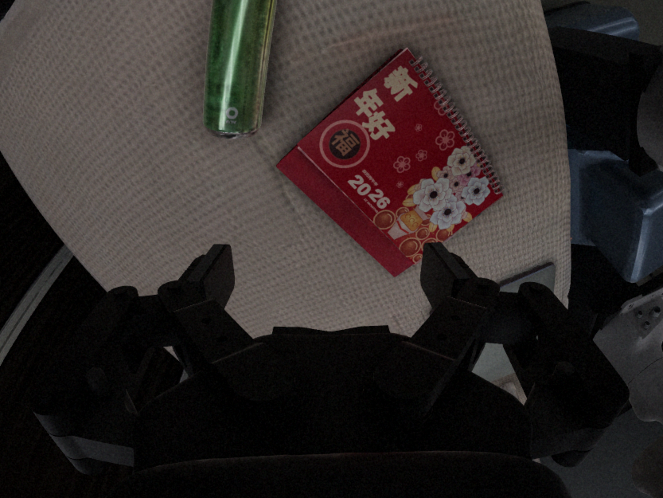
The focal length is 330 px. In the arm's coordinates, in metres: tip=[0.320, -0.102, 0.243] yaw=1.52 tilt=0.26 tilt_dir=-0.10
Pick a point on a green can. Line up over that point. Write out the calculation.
Green can: pixel (244, 24)
Going straight down, the gripper lands at: (327, 129)
Gap right in the picture ≈ -0.064 m
Gap up in the picture ≈ 0.102 m
Picture right, in the arm's axes = (cos(yaw), sin(yaw)) = (cos(1.52), sin(1.52)) = (0.051, 0.999)
Picture up, in the arm's axes = (-sin(yaw), cos(yaw)) = (-0.999, 0.051)
Move = gap right × picture right + gap up × picture up = -0.064 × (0.051, 0.999) + 0.102 × (-0.999, 0.051) = (-0.105, -0.059) m
New position = tip + move = (0.320, -0.102) + (-0.105, -0.059) = (0.215, -0.161) m
Distance to move = √((-0.105)² + (-0.059)²) = 0.120 m
Lined up to begin with (within 0.02 m)? 0.120 ≥ 0.02, so no
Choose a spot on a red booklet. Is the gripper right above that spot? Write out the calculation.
Red booklet: pixel (379, 141)
Going straight down, the gripper lands at: (327, 129)
Gap right in the picture ≈ 0.050 m
Gap up in the picture ≈ -0.011 m
Picture right, in the arm's axes = (cos(yaw), sin(yaw)) = (cos(1.52), sin(1.52)) = (0.051, 0.999)
Picture up, in the arm's axes = (-sin(yaw), cos(yaw)) = (-0.999, 0.051)
Move = gap right × picture right + gap up × picture up = 0.050 × (0.051, 0.999) + (-0.011) × (-0.999, 0.051) = (0.014, 0.049) m
New position = tip + move = (0.320, -0.102) + (0.014, 0.049) = (0.334, -0.053) m
Distance to move = √(0.014² + 0.049²) = 0.051 m
Lined up (within 0.02 m)? 0.051 ≥ 0.02, so no
